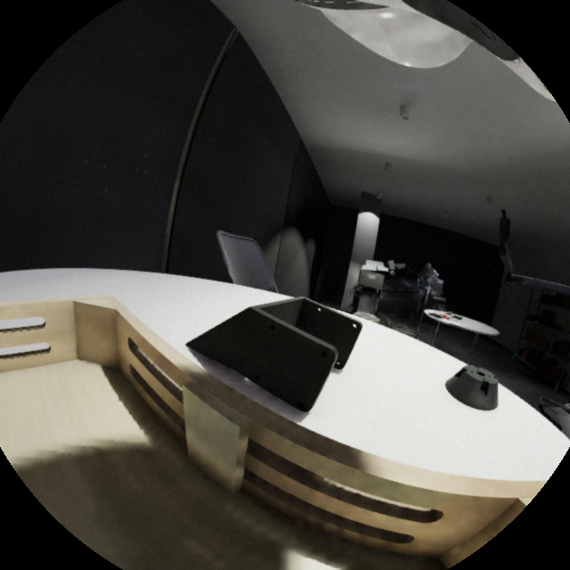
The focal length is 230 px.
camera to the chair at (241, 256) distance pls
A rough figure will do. 83 centimetres or so.
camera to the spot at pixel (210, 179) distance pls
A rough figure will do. 120 centimetres or so.
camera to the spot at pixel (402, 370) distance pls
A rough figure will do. 22 centimetres or so.
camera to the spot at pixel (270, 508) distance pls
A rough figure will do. 6 centimetres or so.
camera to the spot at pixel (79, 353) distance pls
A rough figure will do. 12 centimetres or so.
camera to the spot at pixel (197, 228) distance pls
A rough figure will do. 121 centimetres or so.
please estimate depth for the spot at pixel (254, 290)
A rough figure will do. 54 centimetres.
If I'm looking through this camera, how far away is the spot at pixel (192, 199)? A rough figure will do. About 111 centimetres.
